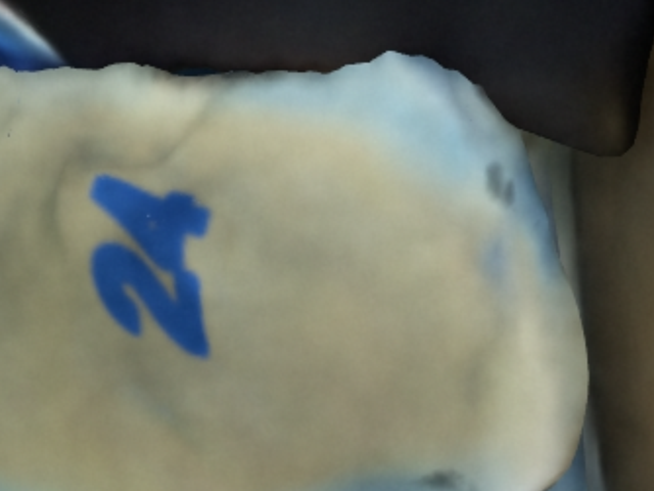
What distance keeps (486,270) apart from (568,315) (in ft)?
0.102

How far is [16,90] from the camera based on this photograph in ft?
0.812

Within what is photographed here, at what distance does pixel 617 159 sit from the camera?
27.4 cm

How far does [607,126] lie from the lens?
0.825ft

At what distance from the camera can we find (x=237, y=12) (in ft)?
0.770

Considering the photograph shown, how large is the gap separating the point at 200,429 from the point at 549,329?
8.0 centimetres

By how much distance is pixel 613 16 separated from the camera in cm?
24.2

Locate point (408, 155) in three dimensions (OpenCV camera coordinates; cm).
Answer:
(1.6, -1.8, 23.6)

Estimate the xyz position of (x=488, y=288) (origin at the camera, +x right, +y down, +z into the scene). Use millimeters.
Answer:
(34, 9, 244)

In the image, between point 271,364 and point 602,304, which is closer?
point 271,364

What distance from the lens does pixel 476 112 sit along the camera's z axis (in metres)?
0.247

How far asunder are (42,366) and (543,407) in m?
0.106

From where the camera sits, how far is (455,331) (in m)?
0.242

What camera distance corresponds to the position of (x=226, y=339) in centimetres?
22.7

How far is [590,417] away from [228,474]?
10.8cm

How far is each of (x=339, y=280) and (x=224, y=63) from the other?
0.163 ft

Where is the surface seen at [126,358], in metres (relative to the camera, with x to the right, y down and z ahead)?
(-0.039, 0.022, 0.234)

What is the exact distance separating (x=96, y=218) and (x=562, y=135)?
0.100m

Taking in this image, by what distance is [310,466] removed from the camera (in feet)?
0.784
